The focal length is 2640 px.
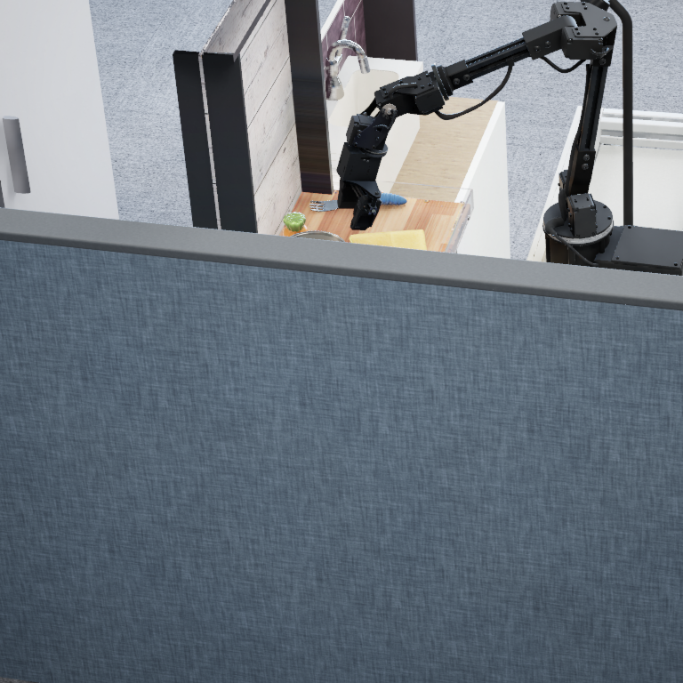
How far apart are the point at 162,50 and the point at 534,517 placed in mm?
2178

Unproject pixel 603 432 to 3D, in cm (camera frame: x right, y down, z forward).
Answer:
(32.7, 11.4, 330.0)

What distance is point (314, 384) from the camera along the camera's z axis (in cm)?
338.2

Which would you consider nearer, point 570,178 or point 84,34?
point 570,178

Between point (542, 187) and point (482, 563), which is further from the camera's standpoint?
point (542, 187)

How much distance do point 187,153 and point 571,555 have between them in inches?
28.42

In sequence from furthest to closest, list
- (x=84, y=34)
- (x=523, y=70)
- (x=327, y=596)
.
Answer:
(x=523, y=70)
(x=84, y=34)
(x=327, y=596)

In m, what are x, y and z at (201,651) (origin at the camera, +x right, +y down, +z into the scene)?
(-0.198, 0.437, 3.729)

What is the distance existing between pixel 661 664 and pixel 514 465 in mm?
364

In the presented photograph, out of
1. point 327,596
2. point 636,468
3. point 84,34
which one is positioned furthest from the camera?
point 84,34

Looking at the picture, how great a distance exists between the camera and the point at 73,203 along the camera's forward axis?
4.53 metres

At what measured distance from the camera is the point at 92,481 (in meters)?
3.59

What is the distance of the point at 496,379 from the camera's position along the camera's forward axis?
3.30m

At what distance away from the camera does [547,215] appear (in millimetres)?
3569

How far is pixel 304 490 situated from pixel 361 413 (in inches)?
6.51

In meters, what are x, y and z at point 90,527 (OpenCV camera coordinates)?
(-0.346, 0.257, 3.643)

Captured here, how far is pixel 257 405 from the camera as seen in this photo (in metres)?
3.43

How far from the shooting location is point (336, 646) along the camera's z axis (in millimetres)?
3649

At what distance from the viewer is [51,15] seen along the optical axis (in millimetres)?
4341

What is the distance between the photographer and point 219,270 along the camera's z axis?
331.4 centimetres

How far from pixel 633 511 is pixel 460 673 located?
406 millimetres

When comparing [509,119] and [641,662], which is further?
[509,119]

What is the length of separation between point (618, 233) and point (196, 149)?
0.59m
